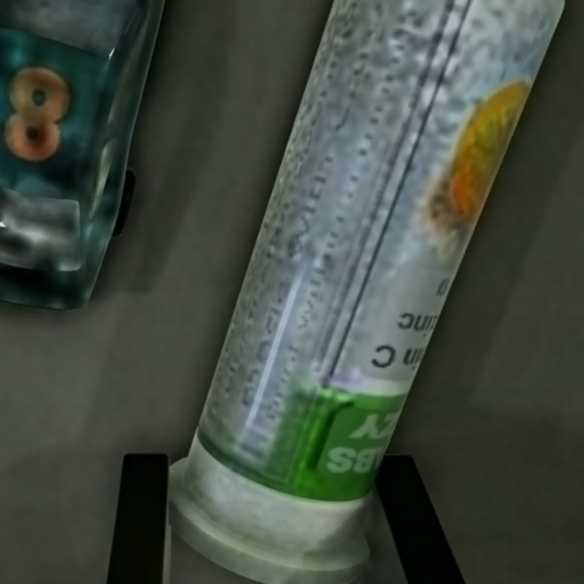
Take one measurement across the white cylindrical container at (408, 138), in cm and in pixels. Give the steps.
Physical size ≈ 2.7 cm
Edge pixels: (276, 178), (463, 253)
Apparent size = sqrt((463 - 276)^2 + (253 - 178)^2) = 201 px
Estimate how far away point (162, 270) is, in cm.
12.5
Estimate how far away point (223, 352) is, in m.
0.11
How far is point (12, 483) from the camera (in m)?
0.14
